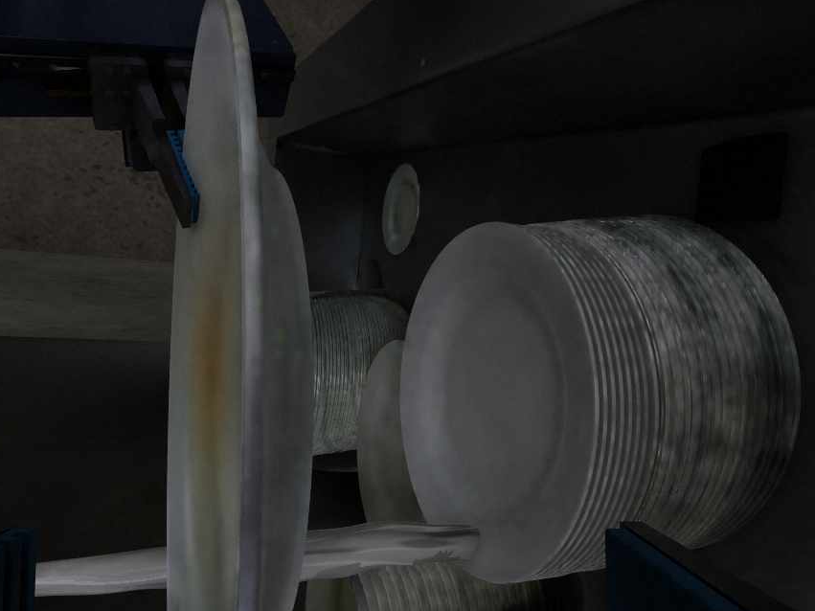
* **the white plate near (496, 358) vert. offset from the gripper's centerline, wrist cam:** Up: 3.1 centimeters
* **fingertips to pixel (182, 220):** Left: 7.6 centimeters, up: 9.5 centimeters, forward: 15.5 centimeters
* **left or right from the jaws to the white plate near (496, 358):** Right
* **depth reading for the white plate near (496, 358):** 41.3 centimeters
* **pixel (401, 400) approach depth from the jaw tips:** 43.0 centimeters
